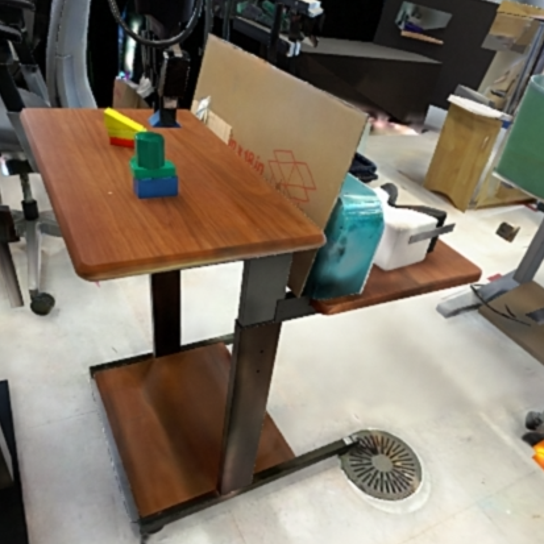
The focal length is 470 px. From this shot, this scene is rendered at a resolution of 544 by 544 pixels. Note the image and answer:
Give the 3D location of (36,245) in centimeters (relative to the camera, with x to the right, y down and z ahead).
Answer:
(-81.0, -8.7, 167.7)

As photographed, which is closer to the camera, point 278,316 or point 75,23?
point 278,316

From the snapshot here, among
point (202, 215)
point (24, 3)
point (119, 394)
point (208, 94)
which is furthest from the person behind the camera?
point (24, 3)

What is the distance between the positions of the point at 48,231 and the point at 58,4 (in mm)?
771

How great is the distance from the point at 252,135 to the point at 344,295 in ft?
1.18

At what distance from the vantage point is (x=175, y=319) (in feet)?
4.51

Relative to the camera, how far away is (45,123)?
93.0 cm

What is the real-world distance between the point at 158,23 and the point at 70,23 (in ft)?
2.86

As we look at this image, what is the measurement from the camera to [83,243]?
23.59 inches

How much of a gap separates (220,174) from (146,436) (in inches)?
28.01

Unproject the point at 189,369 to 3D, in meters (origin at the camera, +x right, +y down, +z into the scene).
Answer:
(-0.246, 0.290, 1.395)

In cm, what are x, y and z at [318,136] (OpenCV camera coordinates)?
(7.2, -20.9, 76.2)

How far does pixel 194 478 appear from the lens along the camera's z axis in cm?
109.1

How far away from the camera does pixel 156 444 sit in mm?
1161

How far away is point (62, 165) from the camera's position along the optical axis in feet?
2.57

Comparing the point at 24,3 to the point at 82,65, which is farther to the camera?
the point at 24,3

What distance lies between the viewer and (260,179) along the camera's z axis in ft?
2.77

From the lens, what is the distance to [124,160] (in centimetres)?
83.5

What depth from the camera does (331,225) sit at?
0.74 m

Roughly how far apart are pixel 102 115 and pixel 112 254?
1.777ft

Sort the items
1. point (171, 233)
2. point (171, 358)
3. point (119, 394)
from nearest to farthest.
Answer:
point (171, 233) < point (119, 394) < point (171, 358)

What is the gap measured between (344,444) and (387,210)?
2.127 feet
